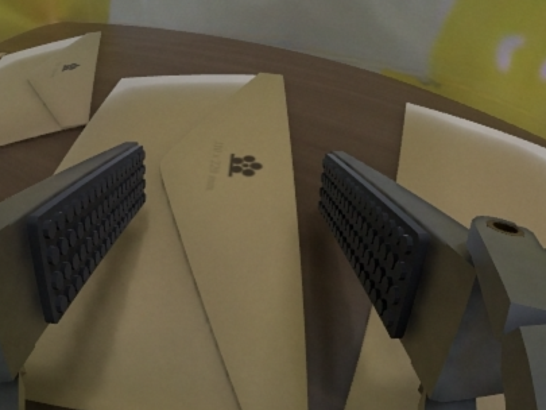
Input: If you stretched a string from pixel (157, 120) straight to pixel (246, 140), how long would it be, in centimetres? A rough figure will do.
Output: About 5 cm
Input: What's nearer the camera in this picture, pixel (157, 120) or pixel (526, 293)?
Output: Pixel (526, 293)
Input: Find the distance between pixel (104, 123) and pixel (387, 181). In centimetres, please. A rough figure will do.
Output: About 16 cm
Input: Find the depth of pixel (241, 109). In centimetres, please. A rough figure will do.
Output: About 20 cm
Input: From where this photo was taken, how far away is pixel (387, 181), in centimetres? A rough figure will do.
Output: About 9 cm
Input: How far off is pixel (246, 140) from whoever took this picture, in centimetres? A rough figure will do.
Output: About 18 cm
